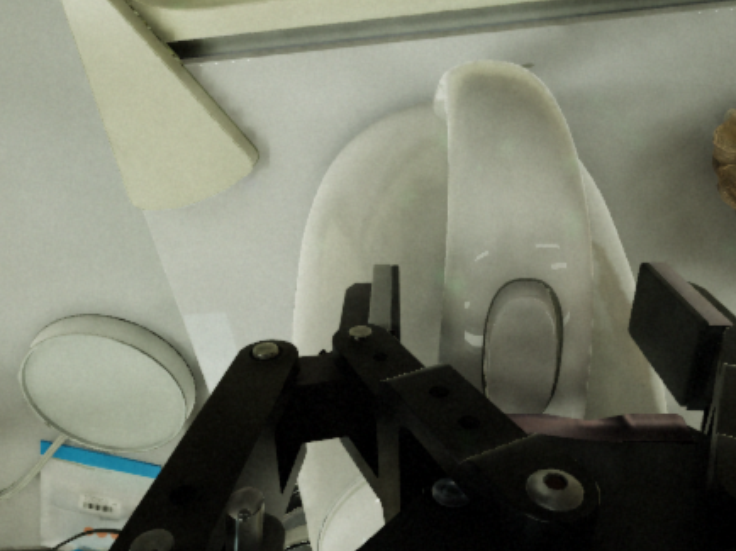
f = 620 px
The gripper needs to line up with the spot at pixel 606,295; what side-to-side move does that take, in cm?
Estimate: 3.6 centimeters right.
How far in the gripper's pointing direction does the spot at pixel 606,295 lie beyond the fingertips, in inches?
1.0 inches from the fingertips.
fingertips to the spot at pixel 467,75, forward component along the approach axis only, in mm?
Still 25 millimeters.
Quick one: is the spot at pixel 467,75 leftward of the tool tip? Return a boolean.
True
